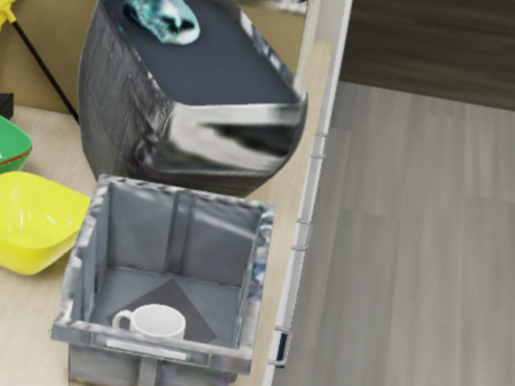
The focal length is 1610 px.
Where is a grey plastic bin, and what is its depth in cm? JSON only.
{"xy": [104, 270], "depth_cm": 257.2}
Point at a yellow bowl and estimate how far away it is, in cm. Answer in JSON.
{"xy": [42, 225], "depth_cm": 267.8}
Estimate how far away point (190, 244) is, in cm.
256.2
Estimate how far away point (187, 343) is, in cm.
225.8
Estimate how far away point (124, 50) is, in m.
2.690
